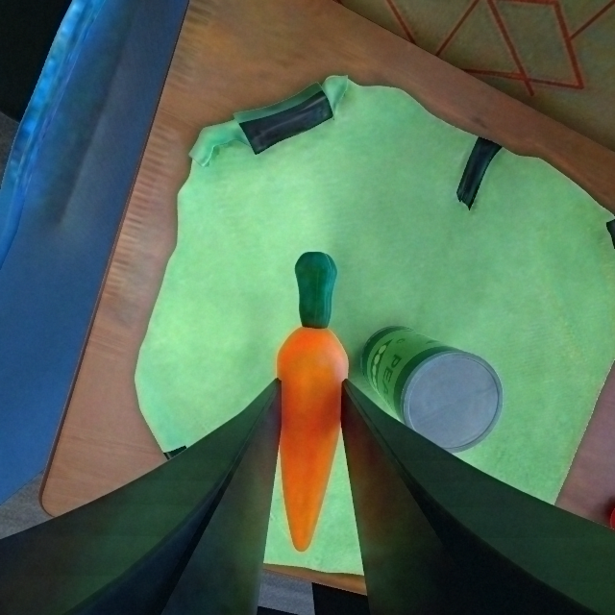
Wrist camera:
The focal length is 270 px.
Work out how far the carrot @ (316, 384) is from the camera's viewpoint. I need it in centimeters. 10 centimeters
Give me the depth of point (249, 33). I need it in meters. 0.15 meters
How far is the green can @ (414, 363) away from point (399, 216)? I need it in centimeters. 9 centimeters
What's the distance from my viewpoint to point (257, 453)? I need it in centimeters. 6 centimeters
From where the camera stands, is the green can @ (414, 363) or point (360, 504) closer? point (360, 504)
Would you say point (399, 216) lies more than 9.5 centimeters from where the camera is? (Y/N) Y
